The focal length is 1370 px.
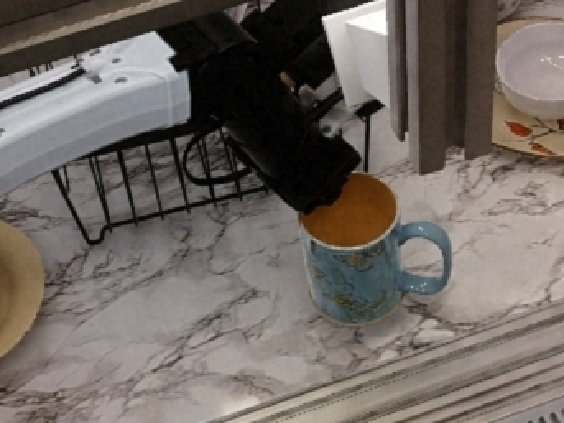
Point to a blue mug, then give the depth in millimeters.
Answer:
[367,239], 1227 millimeters

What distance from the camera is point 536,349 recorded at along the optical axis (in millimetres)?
1223

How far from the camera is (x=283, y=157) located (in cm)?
105.6

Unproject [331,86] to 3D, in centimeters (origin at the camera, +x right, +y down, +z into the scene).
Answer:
(4.0, -10.0, 110.0)

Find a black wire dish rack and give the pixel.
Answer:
[127, 145]

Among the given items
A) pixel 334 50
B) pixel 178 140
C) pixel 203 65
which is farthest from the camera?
pixel 178 140

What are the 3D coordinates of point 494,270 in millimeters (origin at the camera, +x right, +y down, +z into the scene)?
(198, 55, 1281)

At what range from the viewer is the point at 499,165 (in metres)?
1.36

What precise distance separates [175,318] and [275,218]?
0.15 meters

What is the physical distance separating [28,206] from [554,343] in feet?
1.77

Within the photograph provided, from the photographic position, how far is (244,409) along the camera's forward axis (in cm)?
121.3

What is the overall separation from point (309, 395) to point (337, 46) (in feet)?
2.23

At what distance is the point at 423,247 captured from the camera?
4.285 ft

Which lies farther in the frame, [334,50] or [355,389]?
[355,389]

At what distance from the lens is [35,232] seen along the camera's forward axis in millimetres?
1365

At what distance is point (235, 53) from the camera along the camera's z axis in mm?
937

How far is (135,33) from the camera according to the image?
1.364 ft

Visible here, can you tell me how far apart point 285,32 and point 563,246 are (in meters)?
0.43

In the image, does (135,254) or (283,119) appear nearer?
(283,119)
